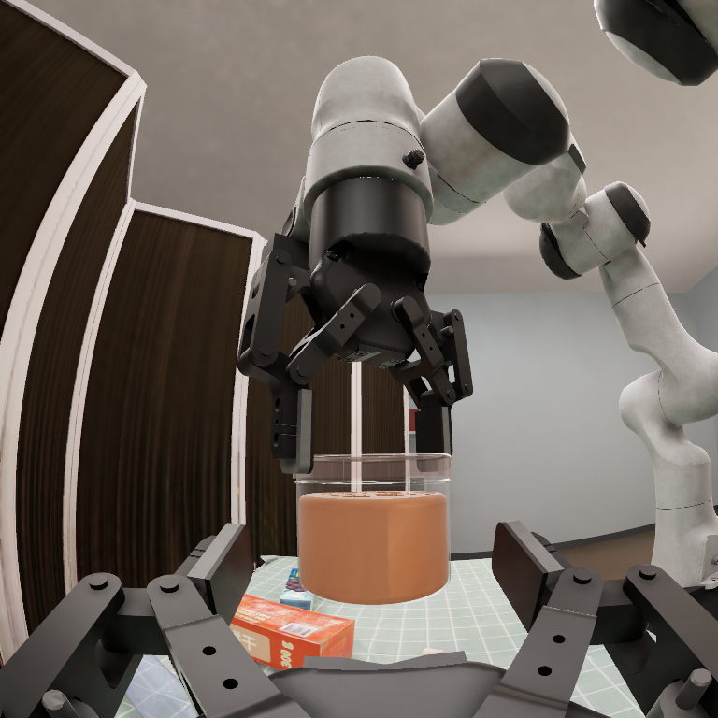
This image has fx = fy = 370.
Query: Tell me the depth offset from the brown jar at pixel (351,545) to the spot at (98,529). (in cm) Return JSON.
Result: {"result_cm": 58.2}
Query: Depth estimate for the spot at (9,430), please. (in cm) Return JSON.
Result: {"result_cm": 35.0}
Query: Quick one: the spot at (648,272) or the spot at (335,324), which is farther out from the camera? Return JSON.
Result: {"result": "spot at (648,272)"}
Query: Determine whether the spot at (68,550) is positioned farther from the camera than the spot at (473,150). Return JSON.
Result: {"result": true}
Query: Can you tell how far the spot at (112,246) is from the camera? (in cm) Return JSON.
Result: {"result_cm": 90.0}
